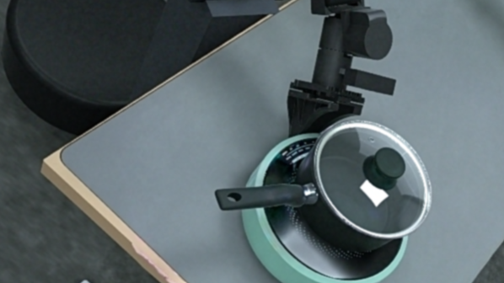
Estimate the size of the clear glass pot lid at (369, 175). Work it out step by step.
Actual span ≈ 19.7 cm
Edge pixels: (325, 131), (419, 226)
Span in the image = sqrt((419 - 325)^2 + (226 - 131)^2) = 134 px
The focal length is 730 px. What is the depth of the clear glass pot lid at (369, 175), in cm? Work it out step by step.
Distance = focal length * actual span / span in the image = 730 * 19.7 / 134 = 107.3 cm
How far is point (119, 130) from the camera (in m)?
1.110
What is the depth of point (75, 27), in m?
1.802
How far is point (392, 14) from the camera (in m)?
1.499
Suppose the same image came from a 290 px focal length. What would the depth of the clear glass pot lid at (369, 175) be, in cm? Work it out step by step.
Distance = focal length * actual span / span in the image = 290 * 19.7 / 134 = 42.6 cm
